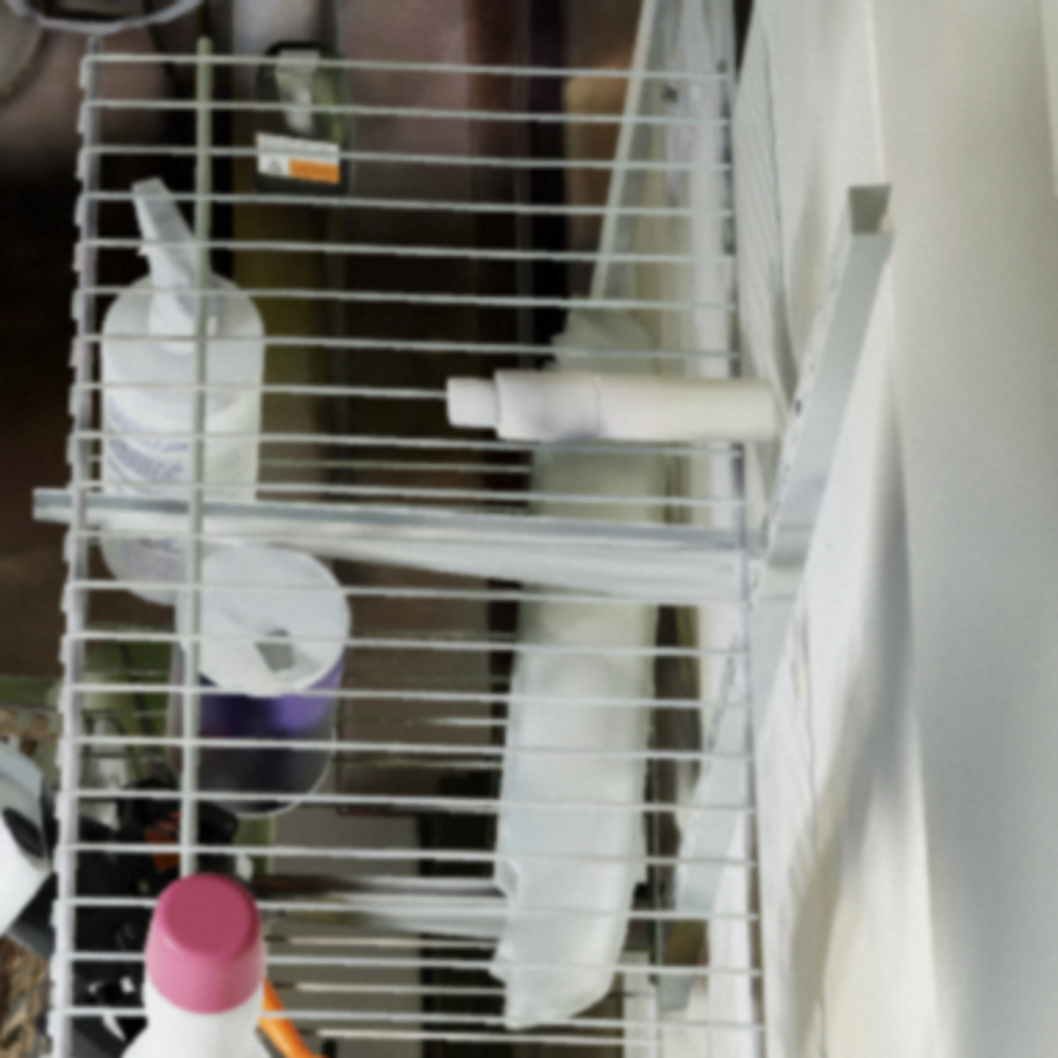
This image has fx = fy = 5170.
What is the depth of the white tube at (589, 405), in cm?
227.7
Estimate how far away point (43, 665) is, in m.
4.04
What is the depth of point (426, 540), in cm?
226.9
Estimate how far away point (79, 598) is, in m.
2.25
